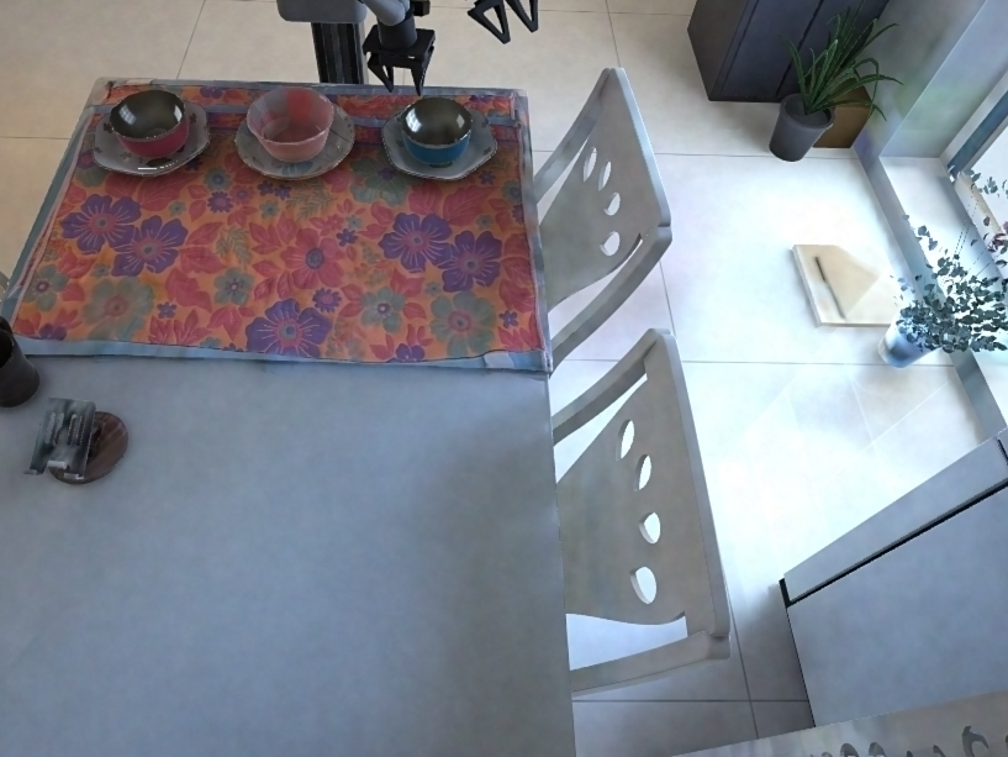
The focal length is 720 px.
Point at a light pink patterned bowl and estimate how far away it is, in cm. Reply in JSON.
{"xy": [295, 122], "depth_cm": 128.6}
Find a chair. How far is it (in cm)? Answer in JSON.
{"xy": [601, 574], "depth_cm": 93.2}
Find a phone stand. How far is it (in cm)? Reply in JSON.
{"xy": [74, 450], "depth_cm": 88.0}
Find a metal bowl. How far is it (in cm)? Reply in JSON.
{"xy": [152, 120], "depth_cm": 126.3}
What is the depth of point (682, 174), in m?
2.335
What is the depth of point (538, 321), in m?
1.078
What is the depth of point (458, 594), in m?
0.857
